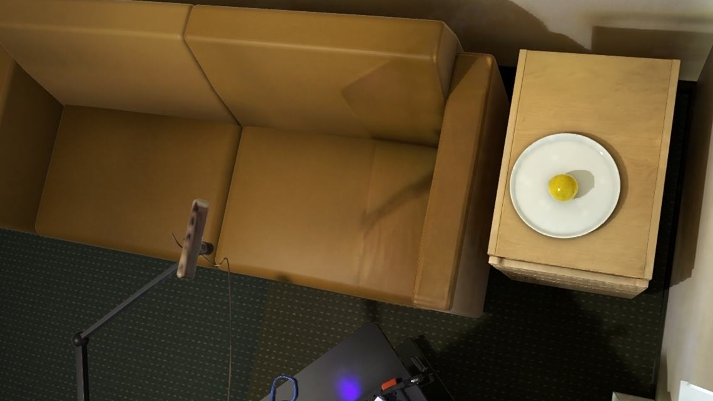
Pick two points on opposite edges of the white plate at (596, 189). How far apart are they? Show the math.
Actual size ≈ 26.7 cm
Edges: (509, 185), (620, 185)
Size in the image = 620 − 509 = 111 px
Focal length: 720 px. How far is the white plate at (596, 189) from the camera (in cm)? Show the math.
Distance = focal length × actual size / size in the image = 720 × 26.7 / 111 = 173.2 cm
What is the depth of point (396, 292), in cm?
219.0
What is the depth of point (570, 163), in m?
1.806
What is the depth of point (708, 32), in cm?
200.1
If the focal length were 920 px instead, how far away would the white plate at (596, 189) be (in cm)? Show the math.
Distance = focal length × actual size / size in the image = 920 × 26.7 / 111 = 221.3 cm
